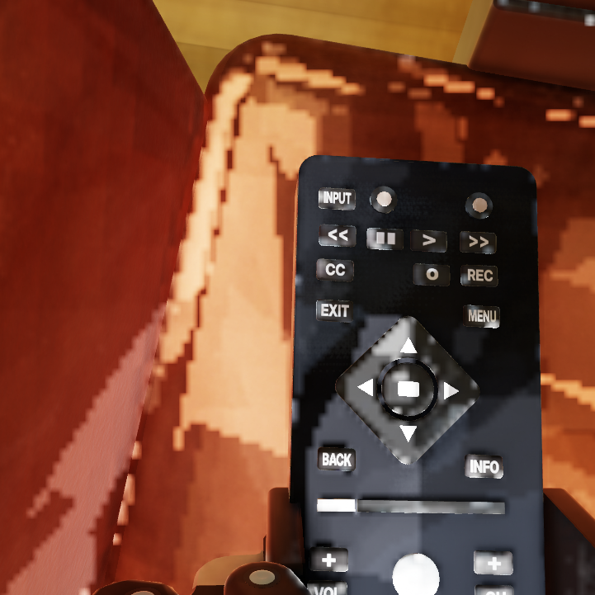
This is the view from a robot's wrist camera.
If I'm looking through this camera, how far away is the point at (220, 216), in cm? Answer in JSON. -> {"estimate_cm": 26.7}
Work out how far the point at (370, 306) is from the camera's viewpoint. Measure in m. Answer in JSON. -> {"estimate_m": 0.155}
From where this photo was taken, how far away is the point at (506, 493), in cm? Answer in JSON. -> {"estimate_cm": 15.1}
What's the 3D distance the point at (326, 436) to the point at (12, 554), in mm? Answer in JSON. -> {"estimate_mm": 88}
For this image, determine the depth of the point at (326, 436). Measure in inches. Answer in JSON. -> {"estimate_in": 6.0}
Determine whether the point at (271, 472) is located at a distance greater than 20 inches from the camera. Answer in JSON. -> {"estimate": false}
